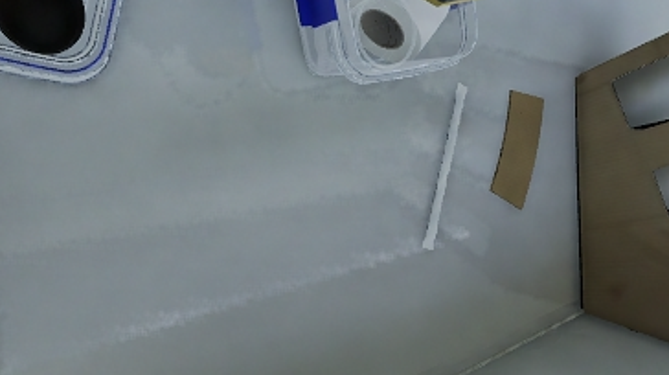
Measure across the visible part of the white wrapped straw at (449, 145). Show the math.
True size ≈ 15.5 cm
Endpoints: (427, 247), (463, 84)
Apparent size = √((463 − 427)² + (247 − 84)²) = 167 px
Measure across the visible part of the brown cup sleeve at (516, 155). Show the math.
True size ≈ 11.6 cm
Endpoints: (507, 200), (529, 93)
Apparent size = √((529 − 507)² + (200 − 93)²) = 109 px
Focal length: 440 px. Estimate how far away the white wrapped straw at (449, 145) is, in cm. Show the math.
Depth = focal length × true size / apparent size = 440 × 15.5 / 167 = 40.8 cm
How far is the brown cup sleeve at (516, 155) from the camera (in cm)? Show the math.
Depth = focal length × true size / apparent size = 440 × 11.6 / 109 = 46.8 cm
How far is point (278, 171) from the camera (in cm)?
32.4
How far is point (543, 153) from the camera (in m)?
0.48
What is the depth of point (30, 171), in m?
0.25
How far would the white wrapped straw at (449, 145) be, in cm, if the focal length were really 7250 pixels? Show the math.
Depth = focal length × true size / apparent size = 7250 × 15.5 / 167 = 672.9 cm
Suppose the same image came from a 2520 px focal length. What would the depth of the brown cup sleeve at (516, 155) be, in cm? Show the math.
Depth = focal length × true size / apparent size = 2520 × 11.6 / 109 = 268.2 cm
